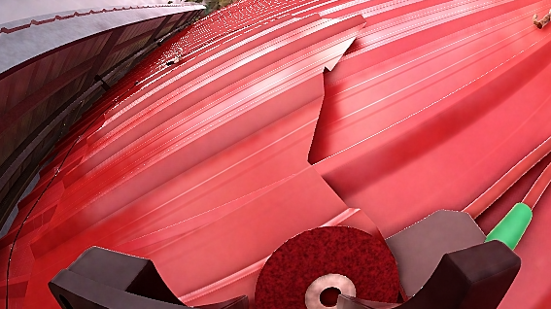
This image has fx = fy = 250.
For alignment with the spot at pixel x=236, y=162, is a left correction of the hand required?
=> yes
Distance of the spot at pixel x=356, y=174 from the lens?
=> about 25 cm
How far is the spot at pixel x=236, y=162 beyond where the jaws currently end, along the gripper axis?
=> about 20 cm
The spot at pixel x=330, y=105 is the target. How far do I shift sideways and vertically to align?
=> 7 cm to the right, 9 cm up
